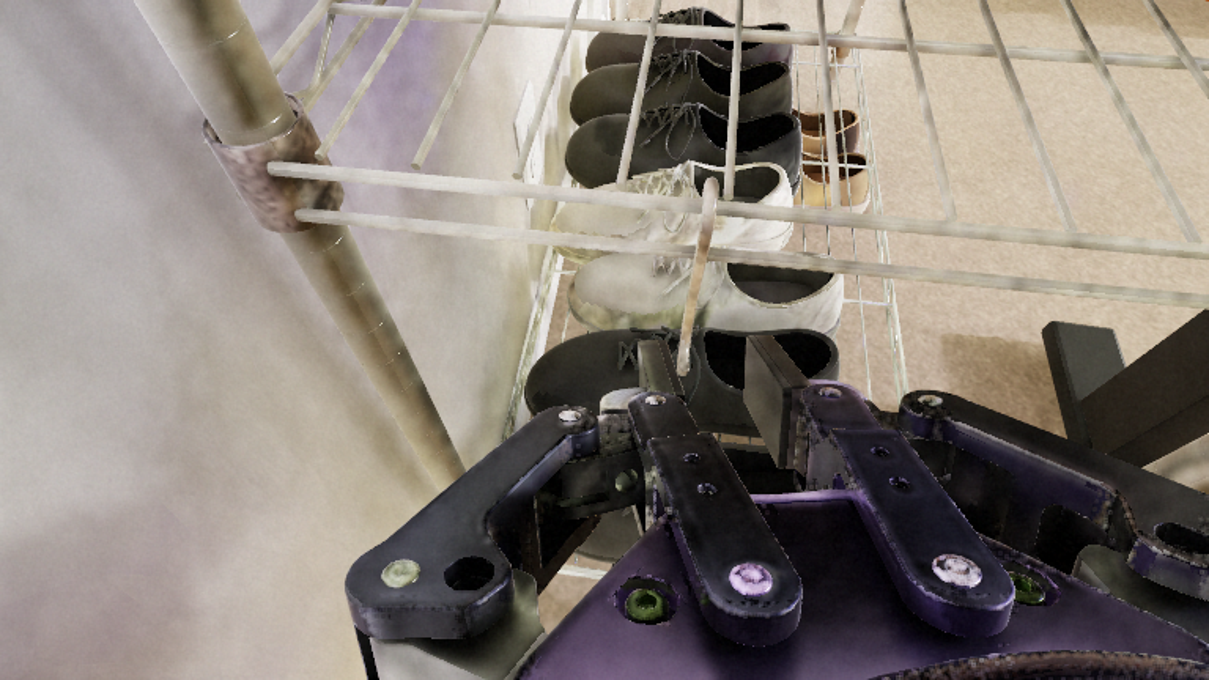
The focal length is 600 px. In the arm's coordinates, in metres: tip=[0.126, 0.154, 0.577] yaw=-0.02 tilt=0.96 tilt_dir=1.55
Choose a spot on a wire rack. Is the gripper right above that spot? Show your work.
Wire rack: at (216, 35)
Spot straight below the gripper: (637, 645)
Error right in the picture ≈ -0.122 m
Error up in the picture ≈ 0.065 m
Picture right, in the arm's axes = (cos(yaw), sin(yaw)) = (cos(-0.02), sin(-0.02)) = (1.000, -0.020)
Picture up, in the arm's axes = (-sin(yaw), cos(yaw)) = (0.020, 1.000)
Move = error right × picture right + error up × picture up = -0.122 × (1.000, -0.020) + 0.065 × (0.020, 1.000) = (-0.121, 0.067) m
Target = tip + move = (0.126, 0.154) + (-0.121, 0.067) = (0.005, 0.221) m
Length of the move = √((-0.121)² + 0.067²) = 0.138 m
Lined up (within 0.02 m)? 0.138 ≥ 0.02, so no
